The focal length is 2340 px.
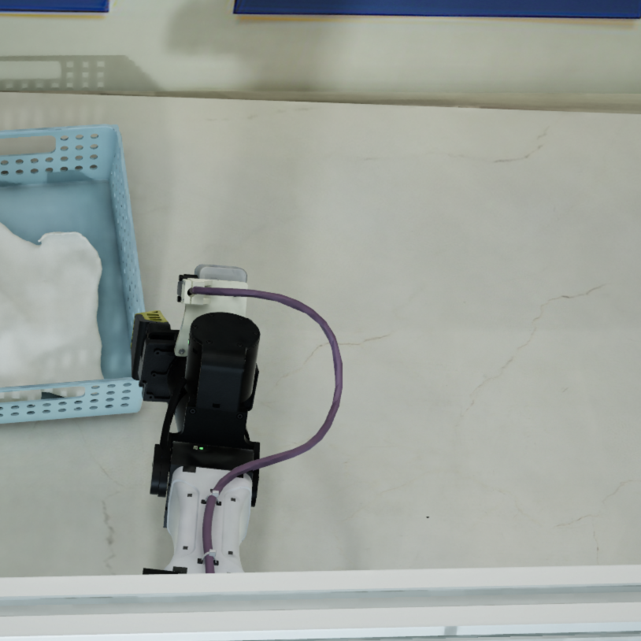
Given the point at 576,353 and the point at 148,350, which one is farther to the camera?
the point at 576,353

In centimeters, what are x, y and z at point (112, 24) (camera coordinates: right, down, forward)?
(-20.8, -29.6, 233.9)

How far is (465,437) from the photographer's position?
2272mm

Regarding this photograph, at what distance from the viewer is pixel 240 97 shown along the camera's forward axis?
2.452 metres

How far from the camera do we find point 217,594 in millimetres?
1073

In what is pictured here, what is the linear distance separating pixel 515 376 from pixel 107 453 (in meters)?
0.412

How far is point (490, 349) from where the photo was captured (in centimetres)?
232.6

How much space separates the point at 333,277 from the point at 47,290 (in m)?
0.290

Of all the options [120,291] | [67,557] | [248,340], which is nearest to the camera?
[248,340]

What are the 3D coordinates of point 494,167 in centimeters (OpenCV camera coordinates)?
(18.1, -15.9, 243.8)

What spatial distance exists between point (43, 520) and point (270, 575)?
1.124m

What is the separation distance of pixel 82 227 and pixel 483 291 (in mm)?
407

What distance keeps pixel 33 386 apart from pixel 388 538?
1.192ft

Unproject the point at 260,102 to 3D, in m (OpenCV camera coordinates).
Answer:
(-0.063, -0.227, 2.447)

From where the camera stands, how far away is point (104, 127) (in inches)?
90.72

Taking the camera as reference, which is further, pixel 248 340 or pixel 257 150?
pixel 257 150

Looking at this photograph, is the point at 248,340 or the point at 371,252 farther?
the point at 371,252

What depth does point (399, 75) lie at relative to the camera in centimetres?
245.2

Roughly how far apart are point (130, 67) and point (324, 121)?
0.688 feet

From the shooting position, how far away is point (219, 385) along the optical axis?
74.08 inches

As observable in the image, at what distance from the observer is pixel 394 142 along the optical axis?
8.005 ft

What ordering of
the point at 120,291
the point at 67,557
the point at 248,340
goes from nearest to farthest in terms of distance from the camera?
the point at 248,340, the point at 67,557, the point at 120,291

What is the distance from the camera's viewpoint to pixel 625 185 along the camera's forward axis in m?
2.446
